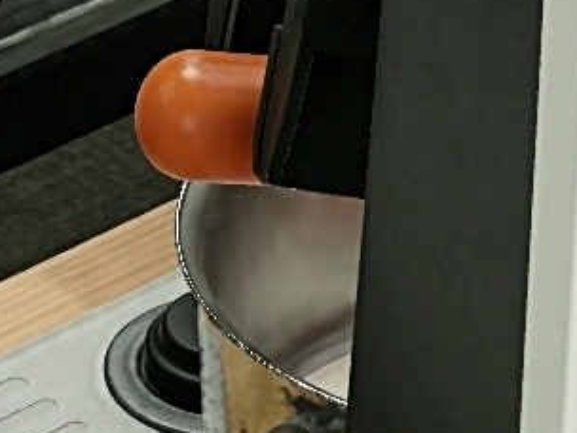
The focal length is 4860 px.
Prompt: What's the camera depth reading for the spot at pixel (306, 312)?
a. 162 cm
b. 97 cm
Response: b. 97 cm

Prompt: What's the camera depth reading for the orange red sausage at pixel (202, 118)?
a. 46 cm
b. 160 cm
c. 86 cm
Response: c. 86 cm

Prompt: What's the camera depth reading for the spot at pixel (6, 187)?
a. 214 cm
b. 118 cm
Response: a. 214 cm

